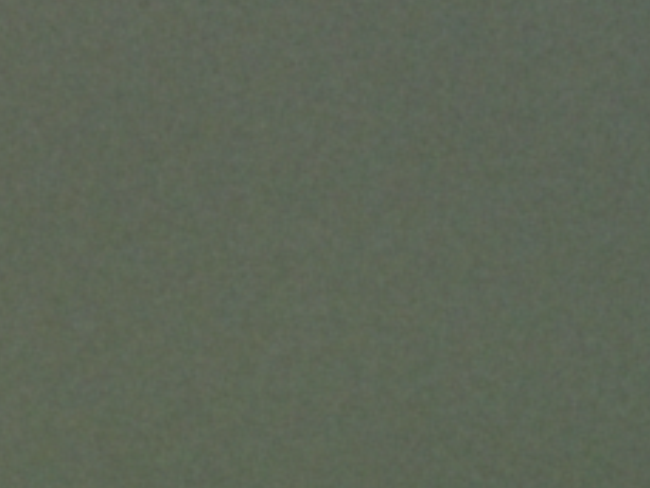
Q1. How far back from the lens is the point at [163, 421]? Round it.
A1. Depth: 1.4m.

Q2. Tell me the distance from the viewpoint to the point at [146, 282]. Round it.
A2. Roughly 1.4m.

Q3. What is the distance between the point at [464, 75] and the point at [134, 225], measured point to point? Round it.
A3. Close to 0.2m.

Q4. How far back from the lens is the point at [464, 191]? Round it.
A4. The depth is 1.4m.

Q5. How far from the point at [163, 421] is the point at [464, 191]? Round it.
A5. Approximately 0.2m.

Q6. What's the distance from my viewpoint to the point at [180, 310]? Round it.
A6. The point at [180, 310] sits about 1.4m away.

Q7. please estimate depth for the point at [183, 415]
Round it.
A7. 1.4m.

Q8. From where this photo was taken, how far away is the point at [464, 75]? Round it.
A8. It's about 1.4m away.

